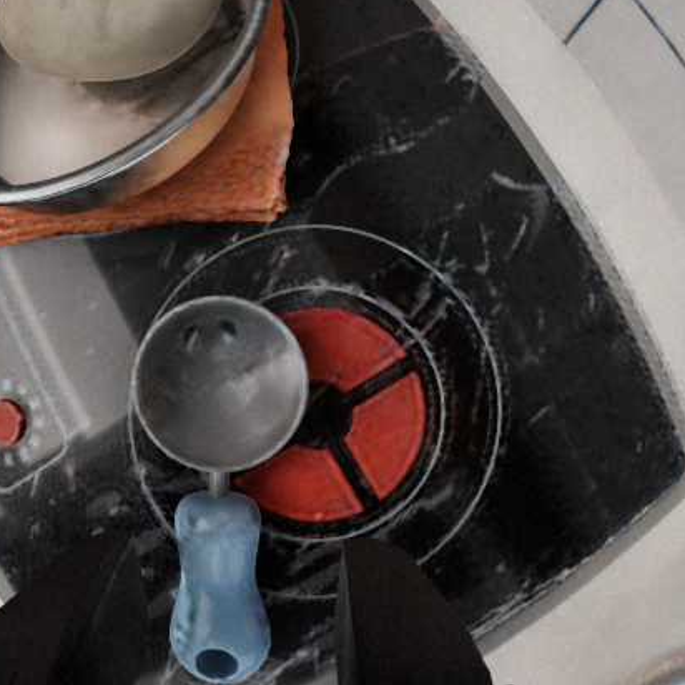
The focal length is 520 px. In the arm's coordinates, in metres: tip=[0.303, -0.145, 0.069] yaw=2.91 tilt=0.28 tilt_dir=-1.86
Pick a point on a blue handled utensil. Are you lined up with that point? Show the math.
Blue handled utensil: at (190, 376)
Spot straight below the gripper: (242, 567)
Offset right in the image ≈ -0.014 m
Offset up in the image ≈ 0.040 m
Image right, in the arm's axes = (cos(yaw), sin(yaw)) = (cos(2.91), sin(2.91)) = (-0.973, 0.230)
Image up, in the arm's axes = (-sin(yaw), cos(yaw)) = (-0.230, -0.973)
Move = offset right · image right + offset up · image up = -0.014 · (-0.973, 0.230) + 0.040 · (-0.230, -0.973) = (0.004, -0.042) m
Goal = tip + move = (0.303, -0.145) + (0.004, -0.042) = (0.307, -0.187) m
Length of the move = √(0.004² + (-0.042)²) = 0.042 m
Lined up (within 0.02 m)? 0.042 ≥ 0.02, so no
